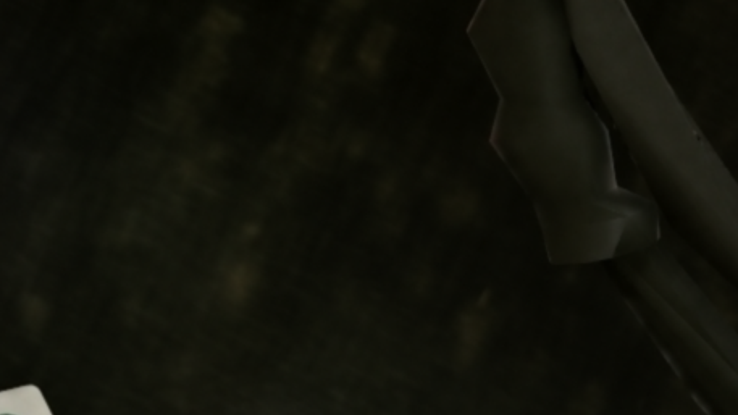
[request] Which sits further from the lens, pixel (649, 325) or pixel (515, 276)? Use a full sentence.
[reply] Of pixel (515, 276) and pixel (649, 325), the more remote from the camera is pixel (515, 276).
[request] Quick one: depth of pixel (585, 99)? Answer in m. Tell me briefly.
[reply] The camera is separated from pixel (585, 99) by 0.483 meters.
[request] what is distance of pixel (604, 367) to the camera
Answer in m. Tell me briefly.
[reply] Pixel (604, 367) is at a depth of 0.785 meters.
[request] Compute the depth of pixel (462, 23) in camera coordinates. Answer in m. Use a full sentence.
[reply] From the viewpoint of this photo, pixel (462, 23) is 0.811 meters away.
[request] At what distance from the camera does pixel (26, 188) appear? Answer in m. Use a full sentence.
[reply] The distance from the camera to pixel (26, 188) comes out to 0.778 meters.
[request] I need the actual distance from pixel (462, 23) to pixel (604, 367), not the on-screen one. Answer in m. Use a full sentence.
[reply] Measured point to point, pixel (462, 23) and pixel (604, 367) are 0.051 meters apart.
